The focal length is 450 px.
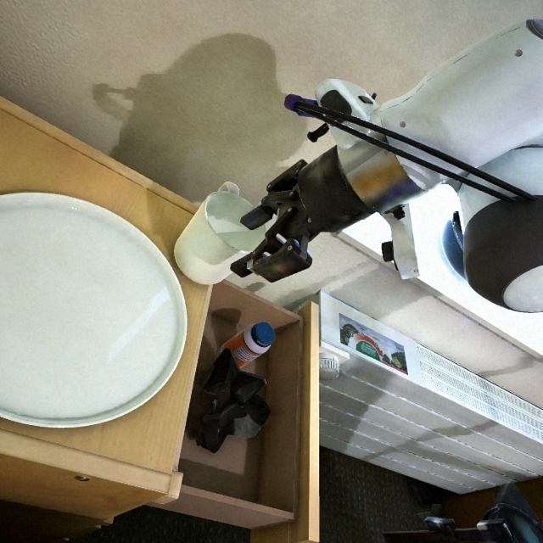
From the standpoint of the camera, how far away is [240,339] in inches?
29.16

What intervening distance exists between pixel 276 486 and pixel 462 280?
63.1 centimetres

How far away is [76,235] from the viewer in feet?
1.70

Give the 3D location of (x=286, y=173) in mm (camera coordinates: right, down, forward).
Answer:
(17, -112, 516)

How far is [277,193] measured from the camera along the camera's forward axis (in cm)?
49.8

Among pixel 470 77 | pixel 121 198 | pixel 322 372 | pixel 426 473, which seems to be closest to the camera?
pixel 470 77

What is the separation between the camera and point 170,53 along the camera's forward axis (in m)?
0.61

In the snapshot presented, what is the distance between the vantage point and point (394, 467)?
4.634 feet

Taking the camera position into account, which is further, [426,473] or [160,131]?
[426,473]

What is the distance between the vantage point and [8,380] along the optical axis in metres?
0.40

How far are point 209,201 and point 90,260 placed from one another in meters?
0.16

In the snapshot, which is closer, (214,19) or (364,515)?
(214,19)

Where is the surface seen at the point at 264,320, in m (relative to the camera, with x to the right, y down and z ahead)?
(-0.013, 0.089, 0.826)

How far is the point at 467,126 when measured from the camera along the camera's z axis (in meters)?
0.33

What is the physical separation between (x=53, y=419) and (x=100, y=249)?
0.657 feet

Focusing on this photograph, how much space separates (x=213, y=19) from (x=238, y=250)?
0.988 feet

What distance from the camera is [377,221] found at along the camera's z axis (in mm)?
922
